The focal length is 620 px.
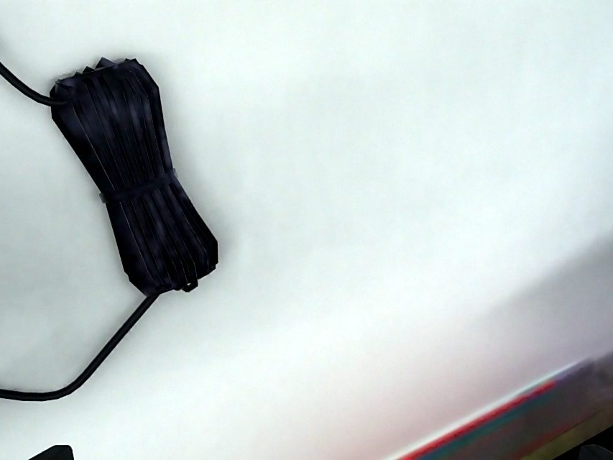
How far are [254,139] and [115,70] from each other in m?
0.052

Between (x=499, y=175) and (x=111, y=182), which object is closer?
(x=111, y=182)

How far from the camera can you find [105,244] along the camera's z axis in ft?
0.678

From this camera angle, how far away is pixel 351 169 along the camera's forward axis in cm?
23.4

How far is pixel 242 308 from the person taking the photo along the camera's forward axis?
23.4 cm

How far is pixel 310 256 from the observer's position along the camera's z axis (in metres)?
0.239

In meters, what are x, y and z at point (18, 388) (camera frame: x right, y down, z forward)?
(-0.097, 0.053, 0.210)

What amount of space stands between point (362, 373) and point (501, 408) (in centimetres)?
8.9

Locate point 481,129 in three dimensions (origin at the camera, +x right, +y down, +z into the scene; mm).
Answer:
(72, -41, 252)

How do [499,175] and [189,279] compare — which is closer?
[189,279]

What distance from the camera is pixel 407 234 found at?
253 mm

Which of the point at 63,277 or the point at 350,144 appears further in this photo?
the point at 350,144

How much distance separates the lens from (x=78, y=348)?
214 mm

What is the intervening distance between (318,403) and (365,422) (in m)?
0.028

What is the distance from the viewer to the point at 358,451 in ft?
0.916

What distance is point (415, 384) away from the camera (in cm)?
28.0

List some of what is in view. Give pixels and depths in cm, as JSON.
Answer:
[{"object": "black cord", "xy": [121, 152], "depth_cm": 19.1}]
